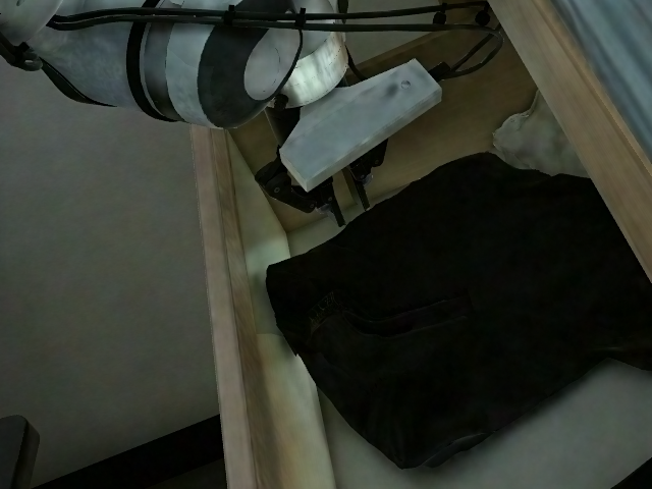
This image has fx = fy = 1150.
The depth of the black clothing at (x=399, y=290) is 94 cm.
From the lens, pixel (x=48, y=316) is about 147 cm away.
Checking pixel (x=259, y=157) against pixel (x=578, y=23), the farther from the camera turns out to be pixel (x=259, y=157).
